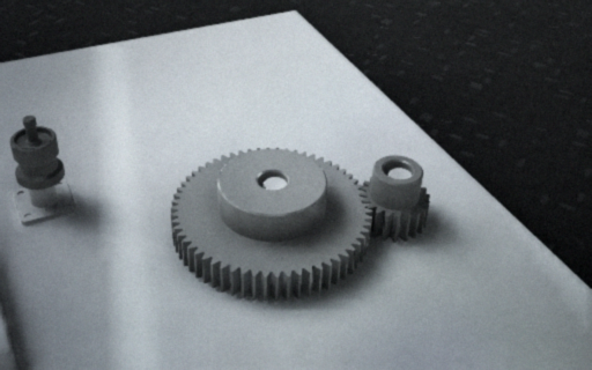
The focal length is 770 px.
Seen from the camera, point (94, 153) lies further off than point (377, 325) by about 2.3in.
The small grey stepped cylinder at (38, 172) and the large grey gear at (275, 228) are 3.0in apart.
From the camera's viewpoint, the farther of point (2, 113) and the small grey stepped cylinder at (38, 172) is point (2, 113).
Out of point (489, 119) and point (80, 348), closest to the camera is point (80, 348).
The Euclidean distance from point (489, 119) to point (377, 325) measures 5.2in.
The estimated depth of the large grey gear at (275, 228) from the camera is 8.9in.
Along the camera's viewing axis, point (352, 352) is 8.2in out.
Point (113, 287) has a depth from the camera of 8.9in.
